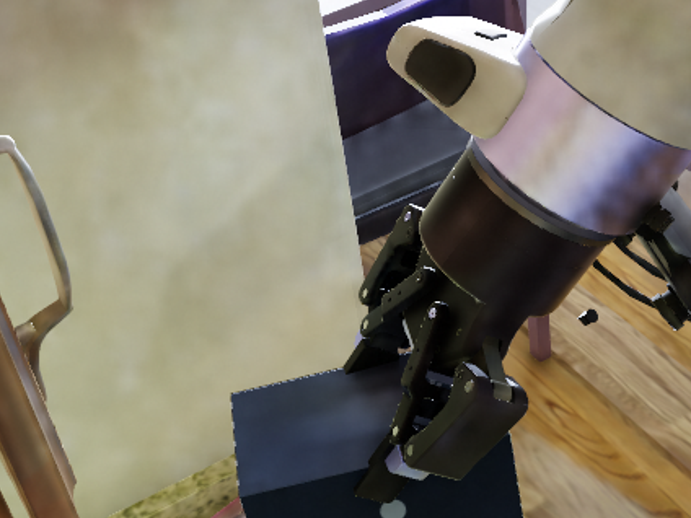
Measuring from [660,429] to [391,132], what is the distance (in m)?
0.747

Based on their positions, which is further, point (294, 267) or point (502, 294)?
point (294, 267)

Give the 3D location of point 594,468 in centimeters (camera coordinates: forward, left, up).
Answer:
(221.5, -45.3, -38.1)

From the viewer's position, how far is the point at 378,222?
2055 mm

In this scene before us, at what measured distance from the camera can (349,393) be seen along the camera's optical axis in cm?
61.2

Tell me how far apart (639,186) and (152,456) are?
1.816 ft

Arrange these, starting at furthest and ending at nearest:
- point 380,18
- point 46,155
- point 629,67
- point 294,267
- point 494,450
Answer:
point 380,18 > point 294,267 > point 46,155 > point 494,450 > point 629,67

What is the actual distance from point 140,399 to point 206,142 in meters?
0.210

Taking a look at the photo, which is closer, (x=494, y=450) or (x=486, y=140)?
(x=486, y=140)

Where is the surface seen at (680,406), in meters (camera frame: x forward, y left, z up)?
(2.303, -0.634, -0.279)

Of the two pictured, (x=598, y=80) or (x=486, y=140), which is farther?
(x=486, y=140)

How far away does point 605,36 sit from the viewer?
1.525 feet

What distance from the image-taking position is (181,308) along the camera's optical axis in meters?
0.877

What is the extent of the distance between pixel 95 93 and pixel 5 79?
5.8 centimetres

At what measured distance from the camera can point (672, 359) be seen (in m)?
2.402

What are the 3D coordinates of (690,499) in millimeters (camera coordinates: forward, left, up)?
(2133, -604, -422)

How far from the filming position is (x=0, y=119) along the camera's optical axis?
73.3 centimetres

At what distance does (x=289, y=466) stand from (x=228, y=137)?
306 millimetres

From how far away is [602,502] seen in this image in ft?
7.062

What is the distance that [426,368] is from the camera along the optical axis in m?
0.548

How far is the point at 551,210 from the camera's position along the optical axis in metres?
0.490

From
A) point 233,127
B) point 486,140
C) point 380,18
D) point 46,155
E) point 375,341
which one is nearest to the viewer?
point 486,140

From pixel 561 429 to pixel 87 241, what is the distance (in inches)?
64.32
